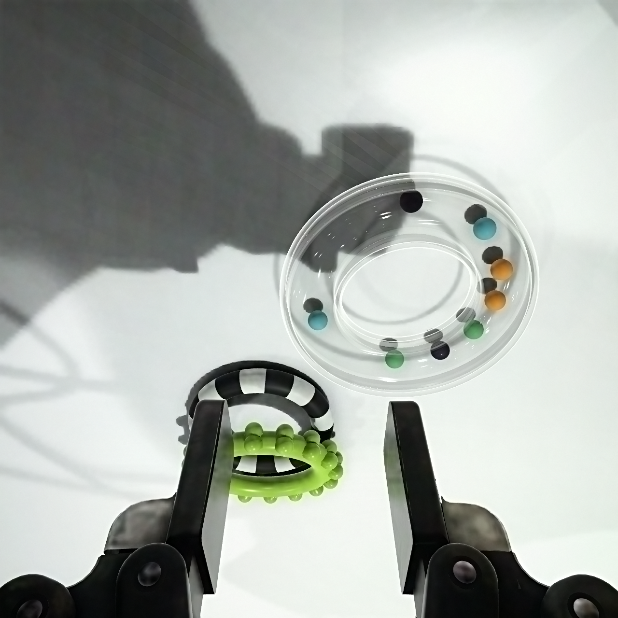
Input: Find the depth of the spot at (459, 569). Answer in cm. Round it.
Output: 9 centimeters.
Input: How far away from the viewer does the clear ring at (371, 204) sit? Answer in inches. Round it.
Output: 6 inches.
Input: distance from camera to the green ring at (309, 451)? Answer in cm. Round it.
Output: 21 centimeters.
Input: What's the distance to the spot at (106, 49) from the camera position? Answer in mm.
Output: 143 millimeters.
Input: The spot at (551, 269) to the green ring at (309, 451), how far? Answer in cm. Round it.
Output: 11 centimeters.
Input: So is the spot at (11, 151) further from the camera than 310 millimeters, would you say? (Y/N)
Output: N.
